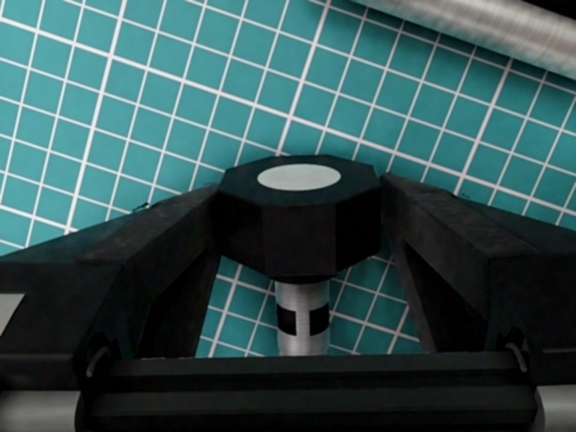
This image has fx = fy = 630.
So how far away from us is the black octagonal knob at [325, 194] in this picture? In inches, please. about 5.5 in
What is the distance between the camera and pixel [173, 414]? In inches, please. about 3.3 in
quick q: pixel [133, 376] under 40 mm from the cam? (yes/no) no
